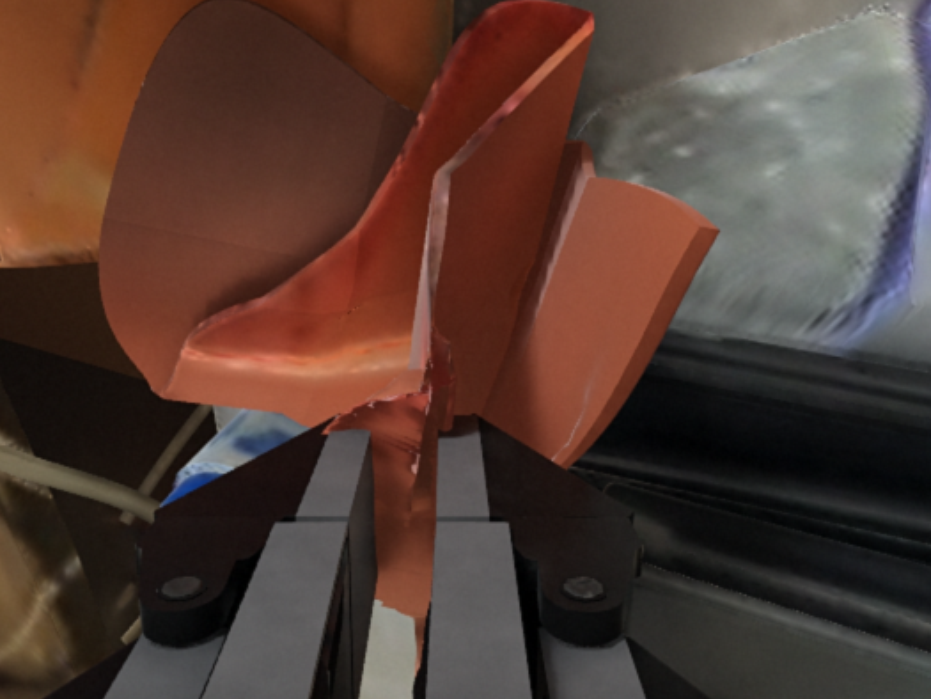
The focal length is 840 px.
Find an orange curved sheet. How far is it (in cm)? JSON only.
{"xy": [453, 249], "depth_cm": 15.7}
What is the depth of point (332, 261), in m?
0.167
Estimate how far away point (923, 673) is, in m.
0.138
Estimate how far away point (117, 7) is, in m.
0.175
